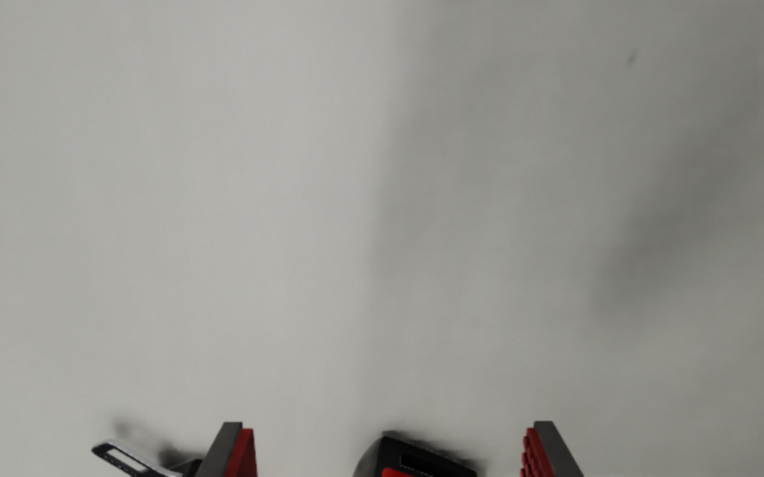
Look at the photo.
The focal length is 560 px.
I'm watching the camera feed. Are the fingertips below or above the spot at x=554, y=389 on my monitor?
Below
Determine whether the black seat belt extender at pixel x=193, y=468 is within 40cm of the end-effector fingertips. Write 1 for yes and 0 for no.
1
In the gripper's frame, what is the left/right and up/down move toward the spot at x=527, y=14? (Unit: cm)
Right by 3.4cm, up by 10.9cm
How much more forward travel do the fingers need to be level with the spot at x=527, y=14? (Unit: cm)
Around 2.2cm
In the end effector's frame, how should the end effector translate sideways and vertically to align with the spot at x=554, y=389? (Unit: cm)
Right by 6.8cm, down by 2.9cm
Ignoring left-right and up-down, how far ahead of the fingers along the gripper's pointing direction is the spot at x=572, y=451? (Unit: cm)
Around 7.9cm
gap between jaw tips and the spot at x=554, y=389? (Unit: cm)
Around 9.9cm
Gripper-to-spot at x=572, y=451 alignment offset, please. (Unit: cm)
Right by 8.3cm, down by 7.0cm
